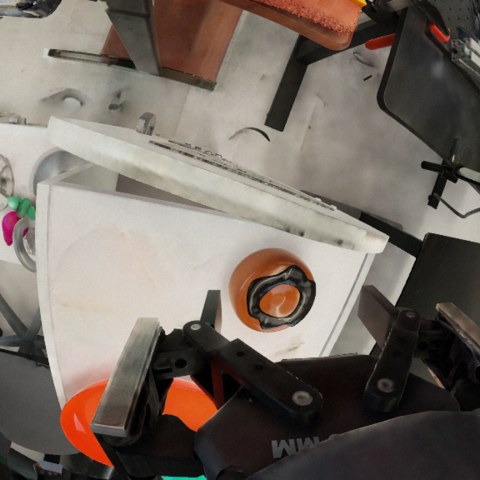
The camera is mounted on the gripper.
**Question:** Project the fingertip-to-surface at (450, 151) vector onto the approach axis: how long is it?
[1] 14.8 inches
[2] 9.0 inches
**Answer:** [2] 9.0 inches

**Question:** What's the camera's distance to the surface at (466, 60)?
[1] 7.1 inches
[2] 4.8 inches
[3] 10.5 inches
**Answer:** [3] 10.5 inches

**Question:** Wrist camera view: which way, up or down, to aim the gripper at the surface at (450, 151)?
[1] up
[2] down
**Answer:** [1] up

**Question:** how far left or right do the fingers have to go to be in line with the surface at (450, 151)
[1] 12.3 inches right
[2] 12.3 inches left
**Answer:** [1] 12.3 inches right

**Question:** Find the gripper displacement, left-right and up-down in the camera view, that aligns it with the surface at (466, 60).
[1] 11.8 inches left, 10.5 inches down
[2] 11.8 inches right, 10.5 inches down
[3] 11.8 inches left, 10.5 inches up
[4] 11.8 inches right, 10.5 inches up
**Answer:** [4] 11.8 inches right, 10.5 inches up

